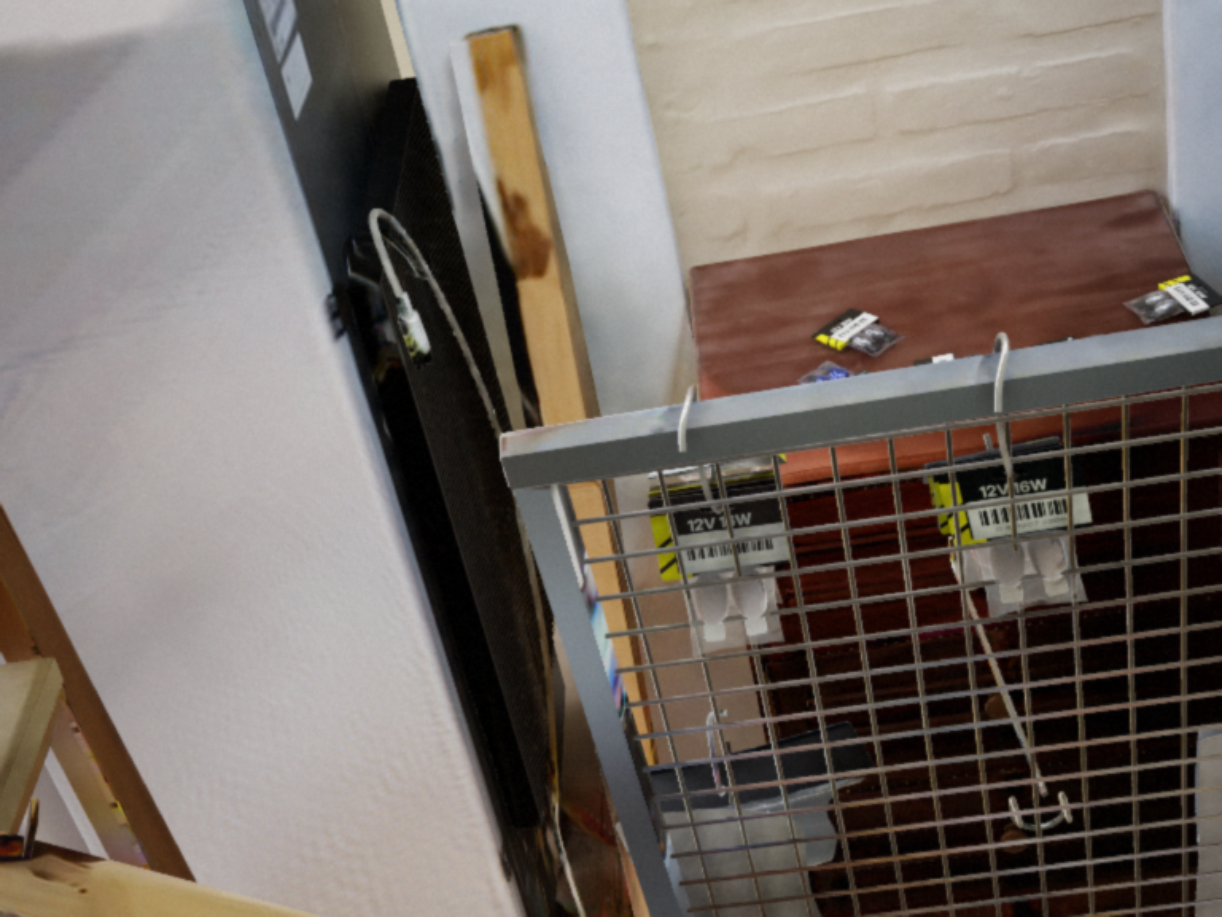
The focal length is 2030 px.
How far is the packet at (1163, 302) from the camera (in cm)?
197.9
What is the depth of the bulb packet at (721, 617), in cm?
92.3
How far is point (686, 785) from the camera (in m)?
1.054
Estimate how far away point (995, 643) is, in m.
1.936
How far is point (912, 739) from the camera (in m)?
2.010
